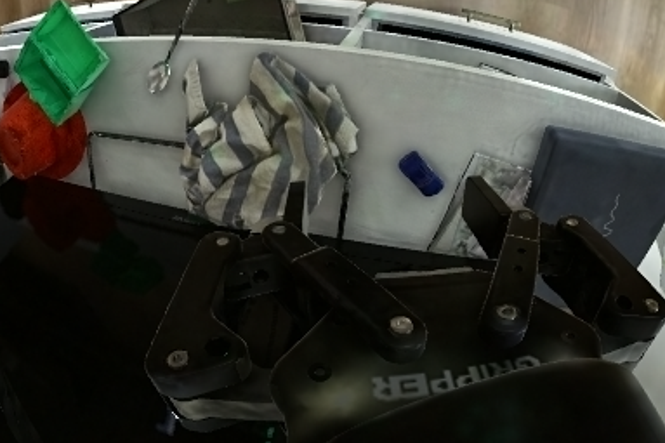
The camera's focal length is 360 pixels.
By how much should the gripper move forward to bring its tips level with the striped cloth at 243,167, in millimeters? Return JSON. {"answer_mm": 257}
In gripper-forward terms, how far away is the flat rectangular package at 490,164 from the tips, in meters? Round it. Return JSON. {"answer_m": 0.25}
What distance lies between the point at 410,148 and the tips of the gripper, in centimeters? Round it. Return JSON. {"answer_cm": 30}
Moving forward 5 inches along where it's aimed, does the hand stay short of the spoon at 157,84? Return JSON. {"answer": true}
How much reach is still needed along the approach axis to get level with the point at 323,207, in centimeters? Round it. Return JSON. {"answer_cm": 31}
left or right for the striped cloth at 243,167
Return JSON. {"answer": "left"}
